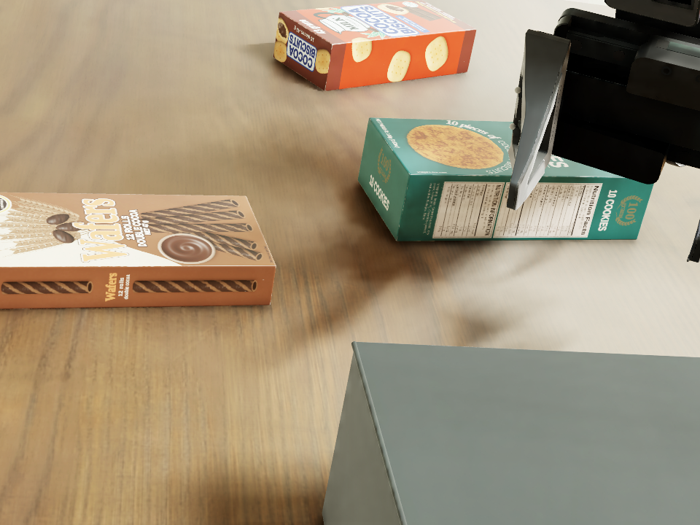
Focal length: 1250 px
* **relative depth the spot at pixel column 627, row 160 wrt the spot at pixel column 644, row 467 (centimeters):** 16
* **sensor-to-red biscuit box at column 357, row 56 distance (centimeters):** 89
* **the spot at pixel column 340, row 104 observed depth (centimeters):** 87
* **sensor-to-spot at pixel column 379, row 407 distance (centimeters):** 42
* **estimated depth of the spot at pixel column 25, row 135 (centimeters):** 75
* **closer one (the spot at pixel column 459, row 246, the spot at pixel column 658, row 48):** spot at pixel column 658, row 48
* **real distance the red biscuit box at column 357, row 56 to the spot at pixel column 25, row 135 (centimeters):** 25
